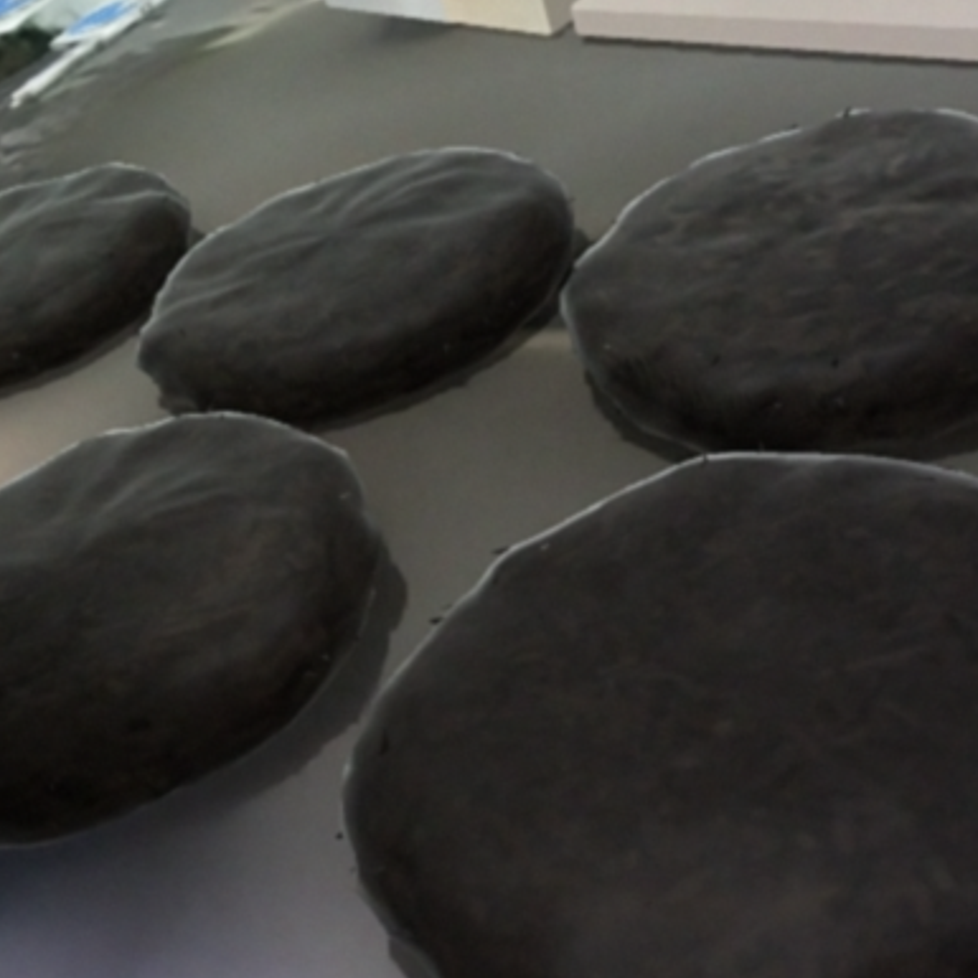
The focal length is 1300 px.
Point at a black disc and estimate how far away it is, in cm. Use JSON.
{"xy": [339, 283], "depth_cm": 56.3}
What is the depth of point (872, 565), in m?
0.338
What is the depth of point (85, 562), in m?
0.445
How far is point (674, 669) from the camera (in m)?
0.333
